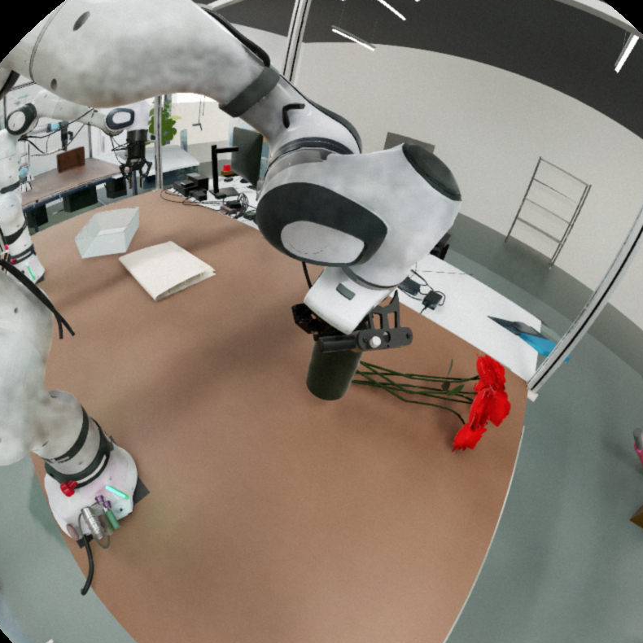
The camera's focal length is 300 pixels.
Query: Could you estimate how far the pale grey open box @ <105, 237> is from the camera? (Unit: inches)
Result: 38.8 in.
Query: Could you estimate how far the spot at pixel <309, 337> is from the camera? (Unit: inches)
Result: 33.2 in.
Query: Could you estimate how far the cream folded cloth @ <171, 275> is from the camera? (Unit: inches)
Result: 37.1 in.
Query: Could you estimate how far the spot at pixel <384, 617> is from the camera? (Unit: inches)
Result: 12.8 in.
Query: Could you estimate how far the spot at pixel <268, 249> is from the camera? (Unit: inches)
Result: 48.0 in.
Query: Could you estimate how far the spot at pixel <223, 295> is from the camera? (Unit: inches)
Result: 36.8 in.
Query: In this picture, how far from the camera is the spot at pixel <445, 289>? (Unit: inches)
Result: 48.0 in.
